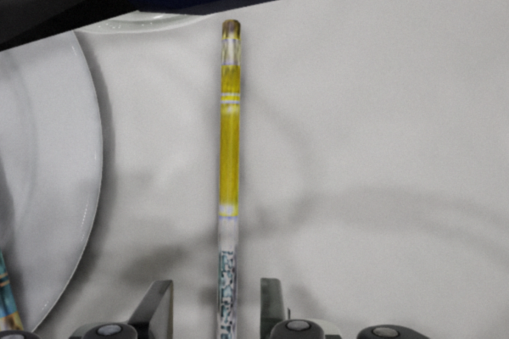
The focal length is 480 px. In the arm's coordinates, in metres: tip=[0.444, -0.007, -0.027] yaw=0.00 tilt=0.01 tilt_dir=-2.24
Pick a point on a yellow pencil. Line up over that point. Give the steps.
Yellow pencil: pixel (226, 69)
Spot straight below the gripper: (221, 288)
Gap right in the image ≈ 0.002 m
Gap up in the image ≈ 0.080 m
Image right, in the arm's axes = (cos(yaw), sin(yaw)) = (cos(0.00), sin(0.00)) = (1.000, 0.000)
Image up, in the arm's axes = (-sin(yaw), cos(yaw)) = (0.000, 1.000)
Move = gap right × image right + gap up × image up = 0.002 × (1.000, 0.000) + 0.080 × (0.000, 1.000) = (0.002, 0.080) m
Target = tip + move = (0.444, -0.007) + (0.002, 0.080) = (0.446, 0.073) m
Length of the move = √(0.002² + 0.080²) = 0.080 m
Lined up to begin with (within 0.02 m)? 0.080 ≥ 0.02, so no
